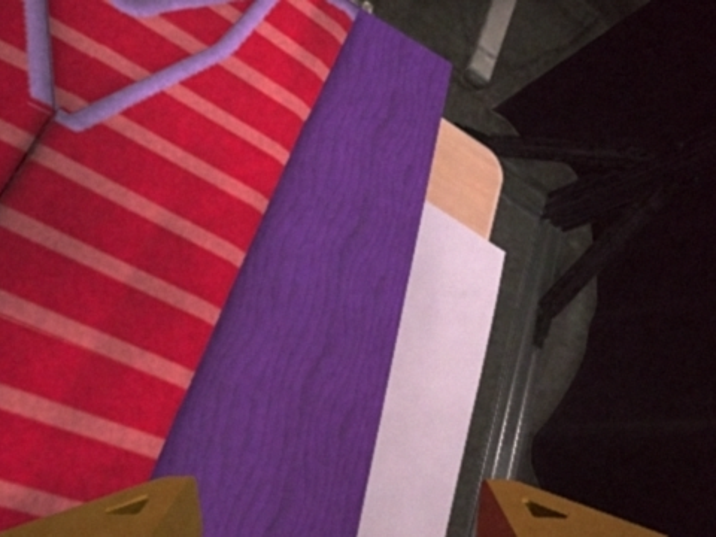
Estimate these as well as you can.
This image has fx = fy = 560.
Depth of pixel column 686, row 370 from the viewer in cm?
About 112.1 centimetres
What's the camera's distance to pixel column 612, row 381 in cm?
About 125.1 centimetres
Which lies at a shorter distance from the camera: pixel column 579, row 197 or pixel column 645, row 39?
Pixel column 645, row 39
